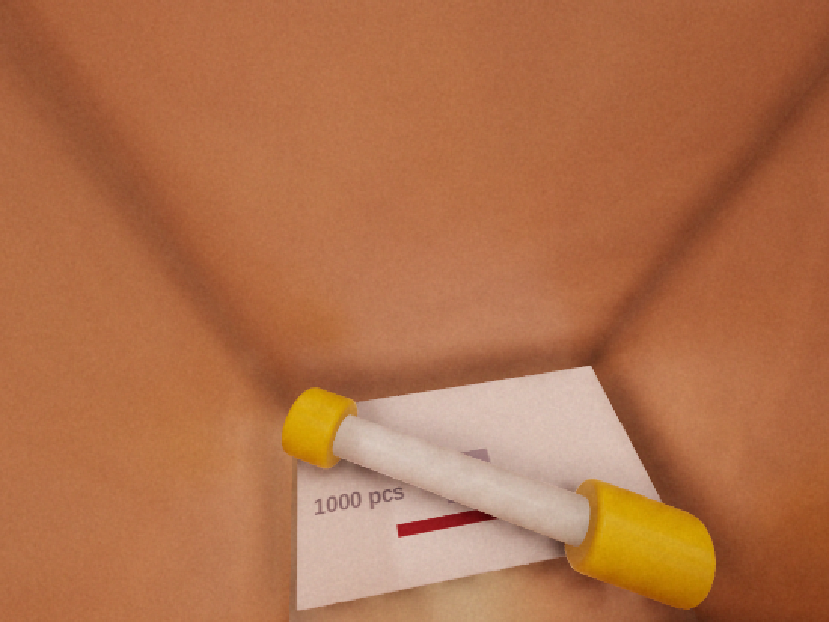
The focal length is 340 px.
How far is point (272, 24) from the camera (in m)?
0.029
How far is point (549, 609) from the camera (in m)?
0.068
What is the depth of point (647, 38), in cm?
3.4
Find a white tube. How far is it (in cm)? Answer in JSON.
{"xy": [642, 545], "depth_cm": 4.8}
